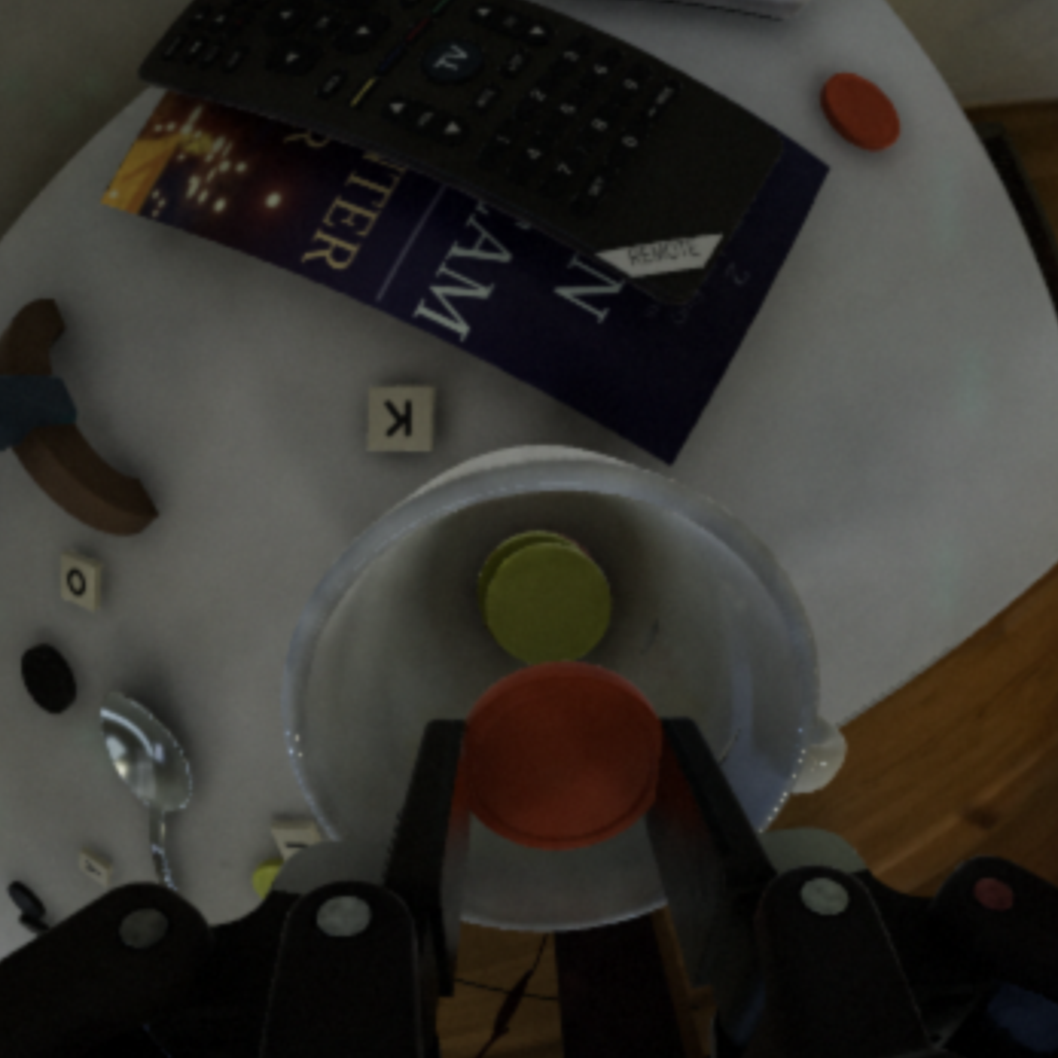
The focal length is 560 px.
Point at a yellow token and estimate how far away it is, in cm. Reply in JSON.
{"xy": [525, 596], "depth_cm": 14.6}
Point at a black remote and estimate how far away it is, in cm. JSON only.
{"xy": [660, 181], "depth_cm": 9.4}
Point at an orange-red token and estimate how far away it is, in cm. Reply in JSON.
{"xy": [852, 99], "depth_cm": 12.1}
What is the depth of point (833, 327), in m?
0.152
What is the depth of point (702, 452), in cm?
16.4
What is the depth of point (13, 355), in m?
0.117
